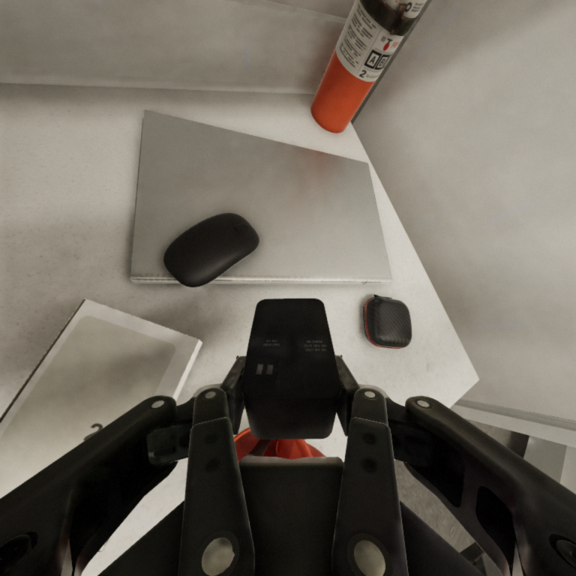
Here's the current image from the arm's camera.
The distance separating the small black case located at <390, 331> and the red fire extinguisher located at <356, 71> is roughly thirty-nine centimetres.
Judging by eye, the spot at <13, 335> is twenty-one centimetres from the camera.
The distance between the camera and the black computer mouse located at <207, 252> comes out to twenty-three centimetres.
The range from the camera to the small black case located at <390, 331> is thirty-one centimetres.
